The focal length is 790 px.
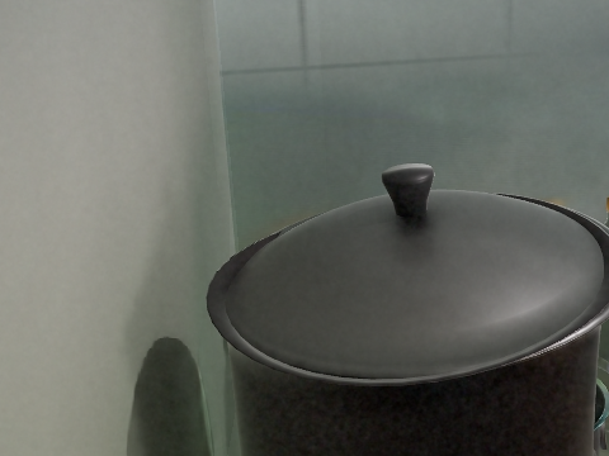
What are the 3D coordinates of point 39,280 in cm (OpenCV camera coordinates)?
(-9.7, 1.9, 29.0)

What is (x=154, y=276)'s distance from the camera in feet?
1.552

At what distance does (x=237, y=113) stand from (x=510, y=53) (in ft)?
0.922

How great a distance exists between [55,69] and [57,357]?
0.115m

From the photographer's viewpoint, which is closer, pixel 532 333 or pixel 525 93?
pixel 532 333

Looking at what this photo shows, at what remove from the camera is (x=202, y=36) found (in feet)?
2.278

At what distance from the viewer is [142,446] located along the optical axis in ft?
1.410

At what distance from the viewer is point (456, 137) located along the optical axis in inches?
32.08

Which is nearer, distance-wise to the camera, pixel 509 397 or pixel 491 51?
pixel 509 397

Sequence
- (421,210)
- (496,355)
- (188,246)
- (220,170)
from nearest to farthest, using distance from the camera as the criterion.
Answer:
(496,355)
(421,210)
(188,246)
(220,170)

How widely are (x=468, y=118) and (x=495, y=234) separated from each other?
45.4cm

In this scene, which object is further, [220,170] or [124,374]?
[220,170]

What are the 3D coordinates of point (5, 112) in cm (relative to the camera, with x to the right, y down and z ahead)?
(-10.1, -3.9, 26.6)

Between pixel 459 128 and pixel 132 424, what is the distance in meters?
0.515

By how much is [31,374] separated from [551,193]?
66.8 cm

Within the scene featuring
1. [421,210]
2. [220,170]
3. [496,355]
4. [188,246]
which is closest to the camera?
[496,355]

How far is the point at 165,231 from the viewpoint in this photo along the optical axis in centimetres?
51.1

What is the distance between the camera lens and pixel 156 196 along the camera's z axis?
0.489 meters

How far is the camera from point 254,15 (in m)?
0.774

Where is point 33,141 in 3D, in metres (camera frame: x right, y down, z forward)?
(-0.100, -0.032, 0.290)

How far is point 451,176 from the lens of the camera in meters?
0.830

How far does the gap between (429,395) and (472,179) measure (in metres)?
0.540

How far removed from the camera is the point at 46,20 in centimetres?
30.8
